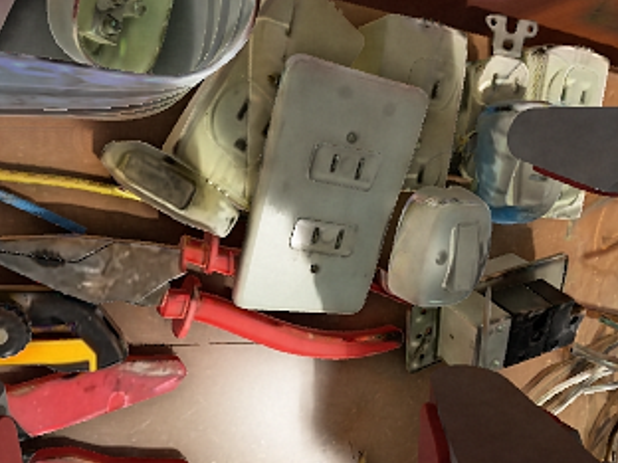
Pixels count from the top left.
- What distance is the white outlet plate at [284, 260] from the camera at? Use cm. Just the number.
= 23.3
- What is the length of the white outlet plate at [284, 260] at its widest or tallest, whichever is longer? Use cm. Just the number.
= 11.1
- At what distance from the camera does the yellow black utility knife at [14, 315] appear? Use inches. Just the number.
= 7.9
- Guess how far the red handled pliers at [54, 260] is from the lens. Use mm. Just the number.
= 207
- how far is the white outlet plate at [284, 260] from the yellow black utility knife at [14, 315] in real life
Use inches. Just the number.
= 4.5
